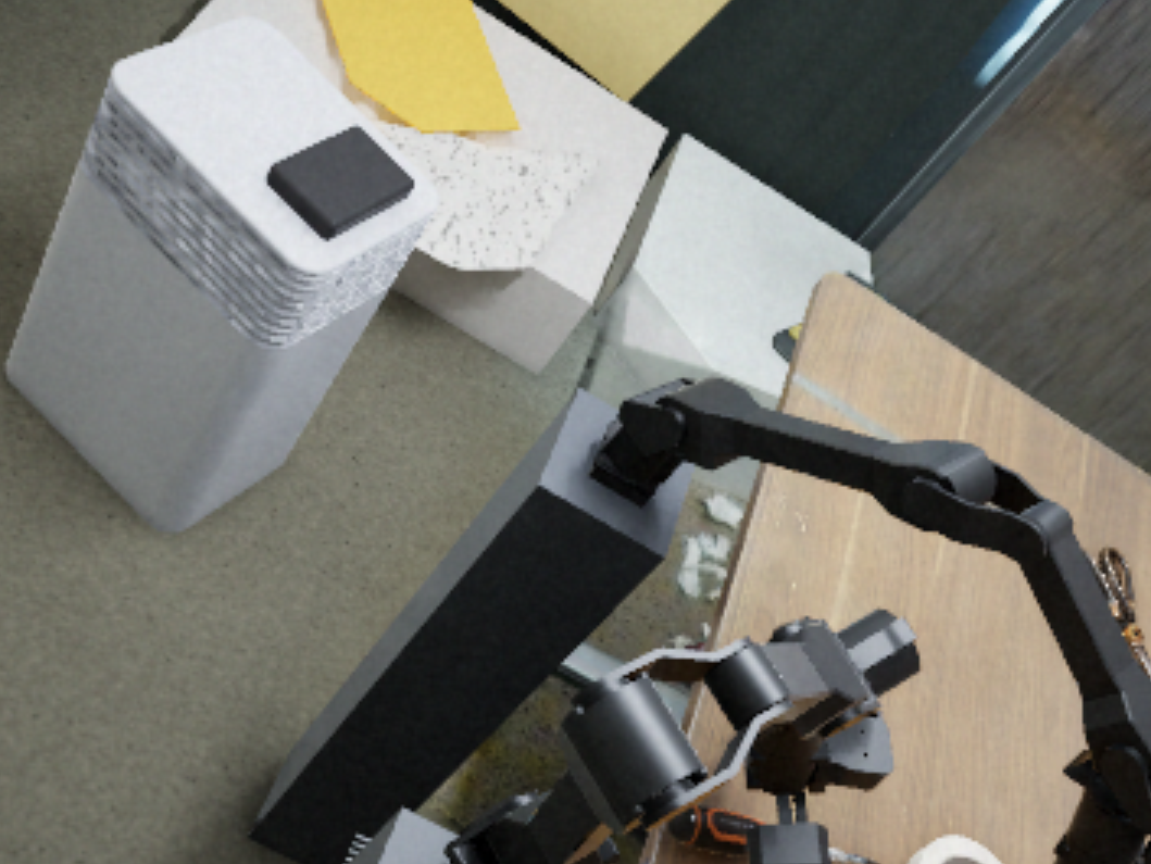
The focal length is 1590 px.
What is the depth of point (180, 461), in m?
2.135
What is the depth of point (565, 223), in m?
2.742
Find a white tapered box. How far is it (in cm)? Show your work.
Location: (197, 334)
Edges: (68, 188), (347, 358)
Apparent span = sqrt((347 - 68)^2 + (358 - 188)^2) = 327 px
Actual span ≈ 41.6 cm
Depth = focal length * actual span / apparent span = 1590 * 41.6 / 327 = 202.3 cm
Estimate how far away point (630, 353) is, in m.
2.905
